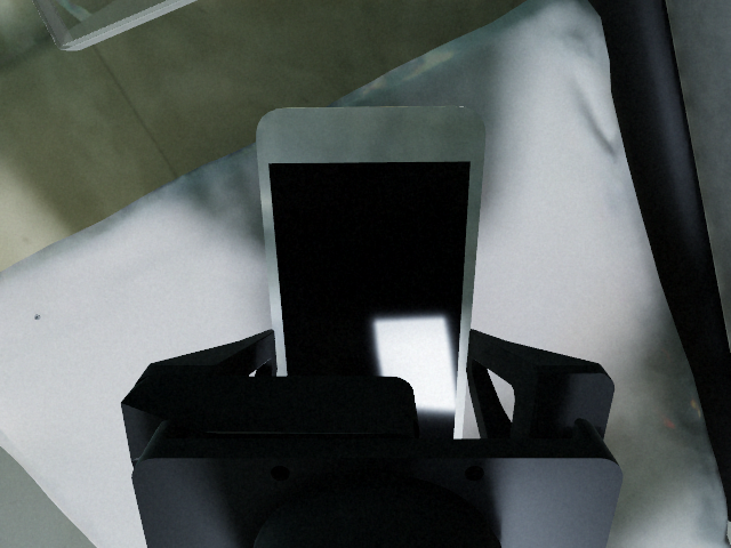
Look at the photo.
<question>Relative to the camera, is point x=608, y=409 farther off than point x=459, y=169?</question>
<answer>No.</answer>
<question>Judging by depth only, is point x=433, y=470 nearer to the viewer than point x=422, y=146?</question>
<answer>Yes.</answer>
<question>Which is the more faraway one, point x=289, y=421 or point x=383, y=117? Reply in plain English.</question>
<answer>It would be point x=383, y=117.</answer>
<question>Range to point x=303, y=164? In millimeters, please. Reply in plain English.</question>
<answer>Estimated at 177 millimeters.</answer>
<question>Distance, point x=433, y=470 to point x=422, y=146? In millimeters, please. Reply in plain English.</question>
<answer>About 108 millimeters, straight-line.</answer>
